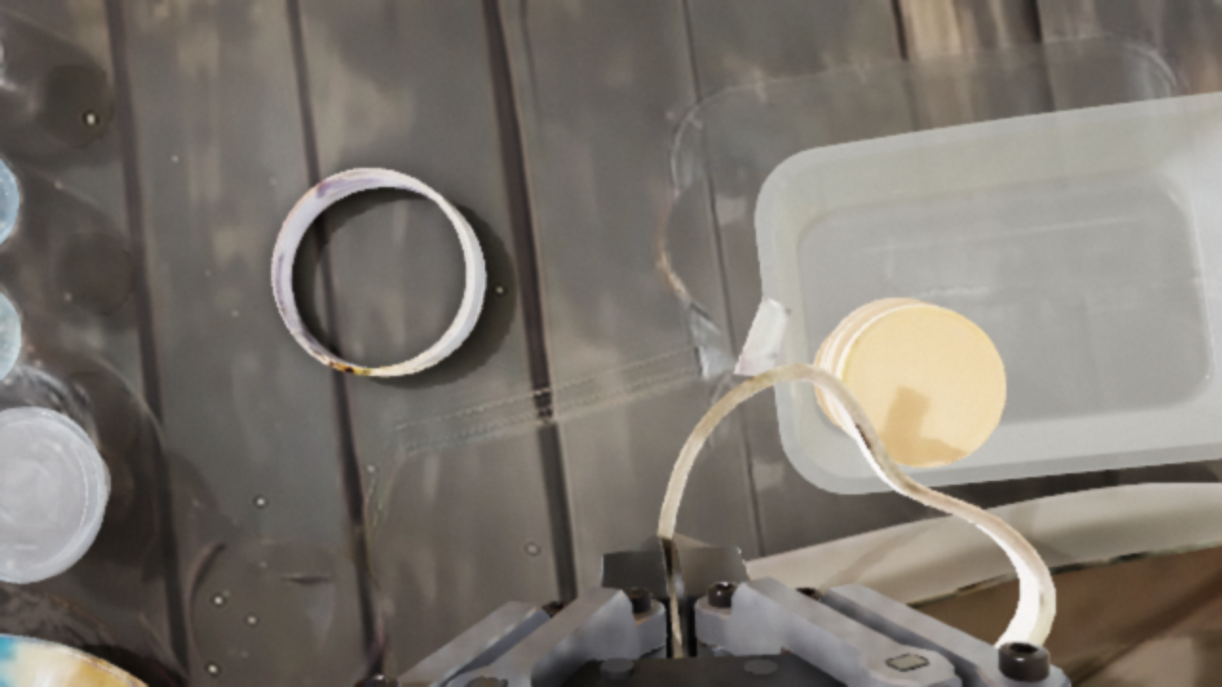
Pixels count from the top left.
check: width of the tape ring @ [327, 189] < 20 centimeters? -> yes
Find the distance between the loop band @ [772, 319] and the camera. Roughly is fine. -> 23 centimeters
